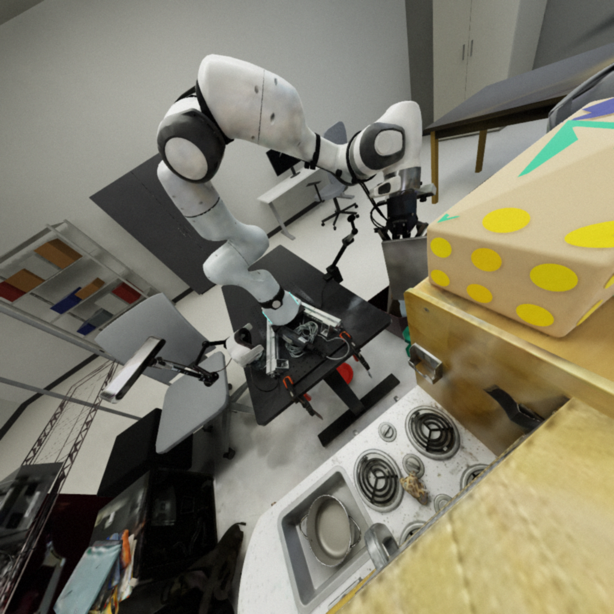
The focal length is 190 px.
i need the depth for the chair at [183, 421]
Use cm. I'd say 110.1 centimeters.
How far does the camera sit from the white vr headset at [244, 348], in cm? It's roughly 71.6 centimeters from the lens.
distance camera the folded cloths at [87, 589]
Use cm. Estimated at 69.5 centimeters.
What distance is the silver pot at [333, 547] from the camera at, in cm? 54.4 centimeters.
